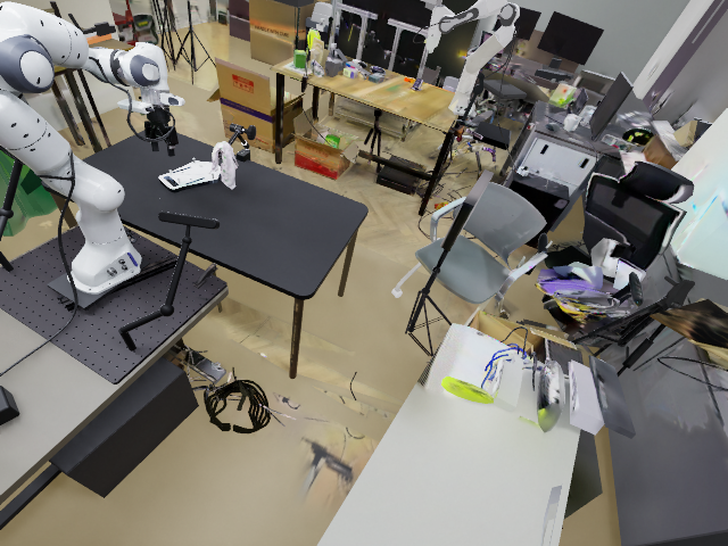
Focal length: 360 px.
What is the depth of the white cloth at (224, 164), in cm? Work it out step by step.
True span ≈ 17.5 cm
Edges: (223, 182), (226, 142)
Span in the image = √((226 − 223)² + (182 − 142)²) = 40 px
Distance = focal length × true span / span in the image = 360 × 17.5 / 40 = 157.5 cm
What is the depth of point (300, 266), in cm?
147.7
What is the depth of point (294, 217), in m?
1.676
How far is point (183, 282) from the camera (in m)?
1.316
